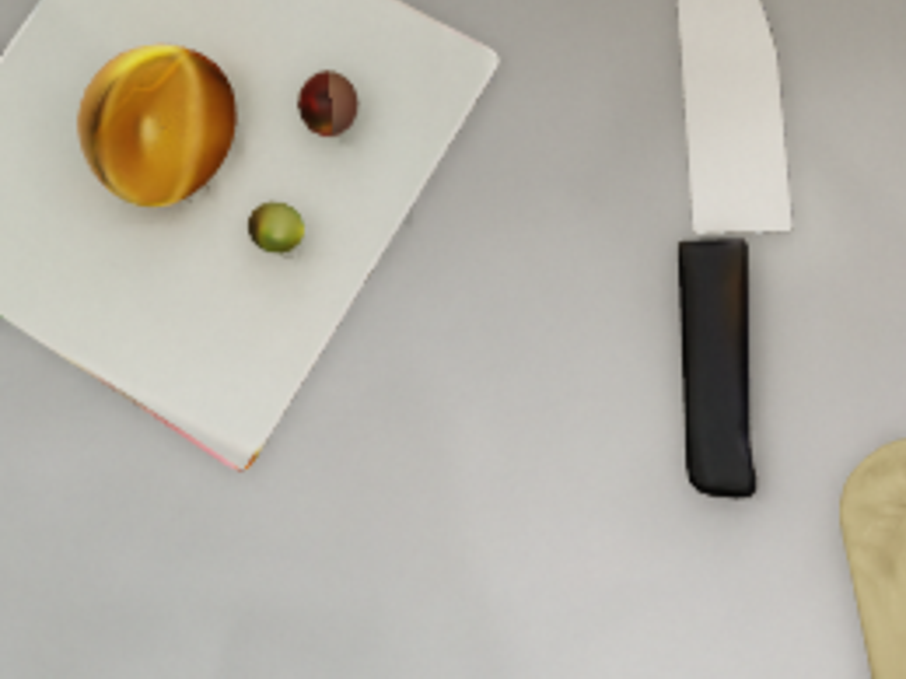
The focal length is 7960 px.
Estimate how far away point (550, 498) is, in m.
3.57
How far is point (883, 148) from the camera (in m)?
3.59
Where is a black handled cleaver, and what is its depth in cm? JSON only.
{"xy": [711, 85], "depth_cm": 360.3}
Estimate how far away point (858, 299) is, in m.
3.58
